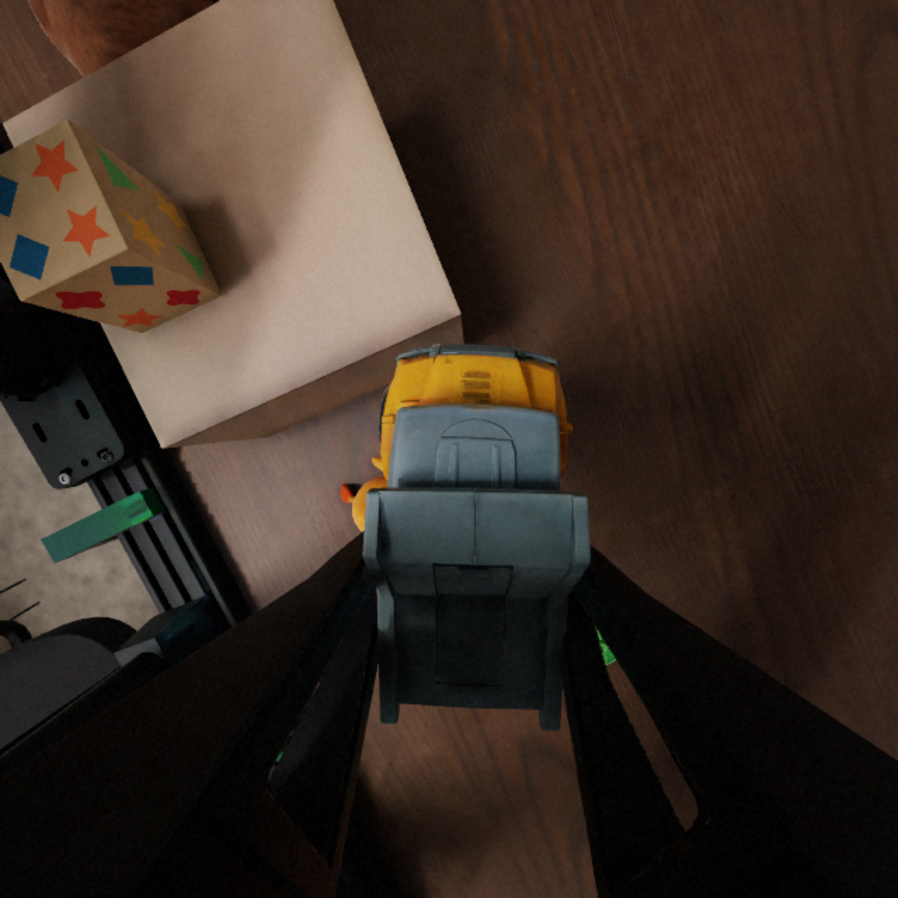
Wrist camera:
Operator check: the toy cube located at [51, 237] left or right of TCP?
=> left
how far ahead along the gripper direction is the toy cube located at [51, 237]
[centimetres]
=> 7.0
